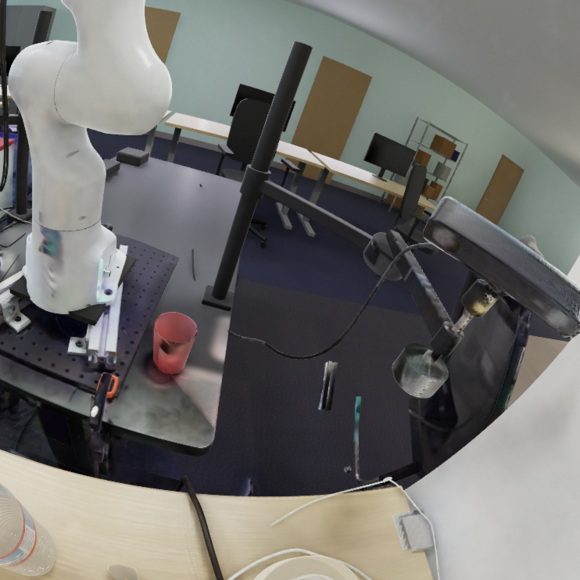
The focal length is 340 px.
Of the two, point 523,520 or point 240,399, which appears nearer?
point 523,520

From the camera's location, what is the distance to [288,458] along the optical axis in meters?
1.30

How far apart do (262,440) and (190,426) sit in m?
0.98

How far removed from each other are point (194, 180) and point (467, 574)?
4.626ft

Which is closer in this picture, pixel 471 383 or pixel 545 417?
pixel 545 417

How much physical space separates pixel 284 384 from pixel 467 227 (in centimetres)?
150.0

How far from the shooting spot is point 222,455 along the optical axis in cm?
120.3

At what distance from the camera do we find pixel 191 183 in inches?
47.82

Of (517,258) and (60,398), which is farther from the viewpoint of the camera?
(60,398)

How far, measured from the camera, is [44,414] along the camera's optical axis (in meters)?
0.98

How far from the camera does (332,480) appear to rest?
1270 mm

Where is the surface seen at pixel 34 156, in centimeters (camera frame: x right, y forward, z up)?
(-32.5, 31.3, 16.5)

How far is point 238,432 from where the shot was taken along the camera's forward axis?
1.32 metres

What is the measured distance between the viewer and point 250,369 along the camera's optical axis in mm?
1646

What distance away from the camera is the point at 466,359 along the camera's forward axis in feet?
2.10

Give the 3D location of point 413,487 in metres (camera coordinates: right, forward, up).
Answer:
(0.197, 0.446, -0.314)

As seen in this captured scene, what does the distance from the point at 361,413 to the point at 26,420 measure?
1.54 metres
